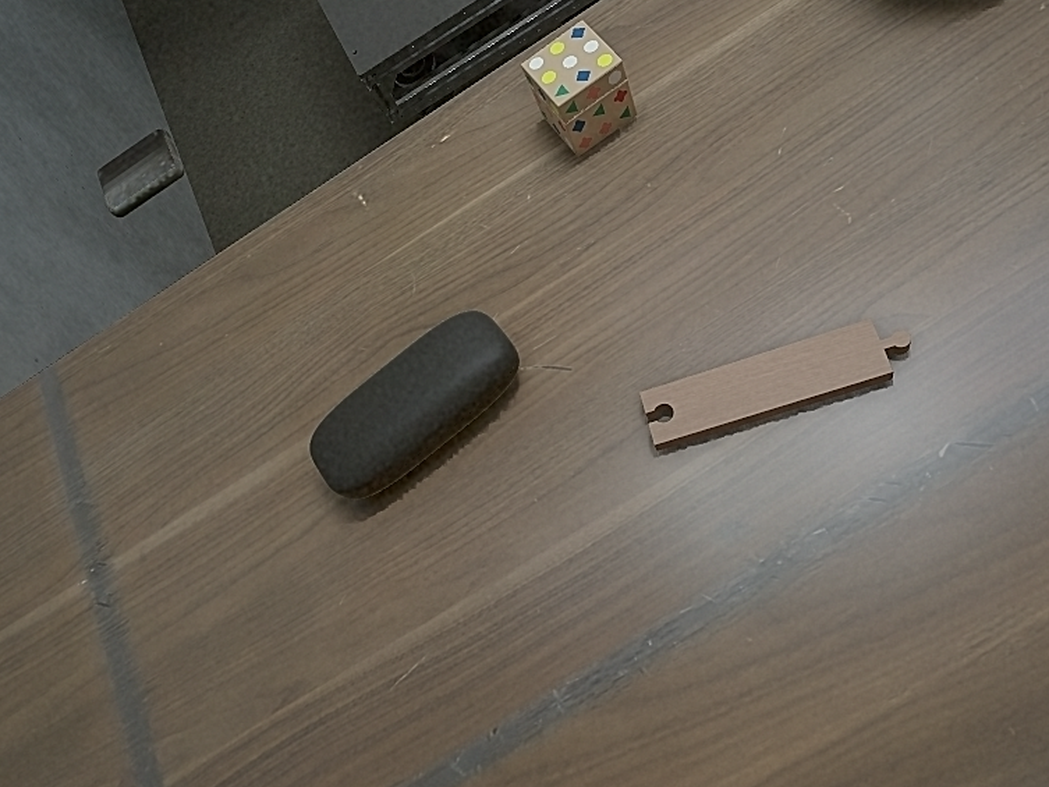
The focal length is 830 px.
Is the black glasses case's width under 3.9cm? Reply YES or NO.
NO
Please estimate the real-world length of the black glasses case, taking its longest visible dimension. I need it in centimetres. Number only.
15.7
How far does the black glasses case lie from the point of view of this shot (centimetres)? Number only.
55.3
